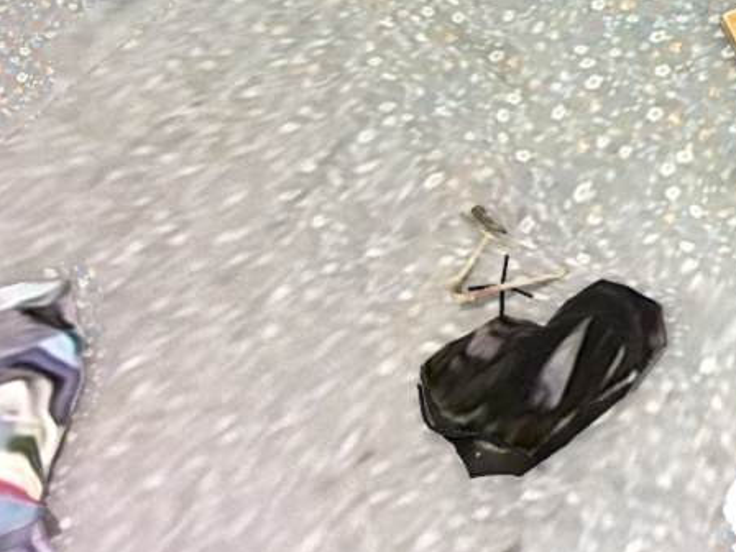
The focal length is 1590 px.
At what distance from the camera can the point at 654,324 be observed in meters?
1.518

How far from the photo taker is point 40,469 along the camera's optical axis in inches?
61.13

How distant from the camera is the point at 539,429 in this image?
57.90 inches

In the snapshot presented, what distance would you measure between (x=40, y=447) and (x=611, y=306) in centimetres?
56.8

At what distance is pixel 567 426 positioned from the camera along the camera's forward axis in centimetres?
146.9

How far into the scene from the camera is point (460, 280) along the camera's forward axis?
1561mm

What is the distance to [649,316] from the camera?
1.520 m

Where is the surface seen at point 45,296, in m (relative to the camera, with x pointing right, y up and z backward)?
(-0.335, -0.022, -1.636)

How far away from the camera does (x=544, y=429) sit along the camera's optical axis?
1.470 metres

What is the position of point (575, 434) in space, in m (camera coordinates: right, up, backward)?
(0.188, -0.144, -1.487)

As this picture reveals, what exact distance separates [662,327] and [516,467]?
0.193 m

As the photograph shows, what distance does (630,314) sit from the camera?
4.977 ft

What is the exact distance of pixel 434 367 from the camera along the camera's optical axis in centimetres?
152.4

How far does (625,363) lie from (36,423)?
568 mm

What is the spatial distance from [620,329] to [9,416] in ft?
1.953

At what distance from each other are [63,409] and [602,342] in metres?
0.532

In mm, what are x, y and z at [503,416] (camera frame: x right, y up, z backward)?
(123, -128, -1480)
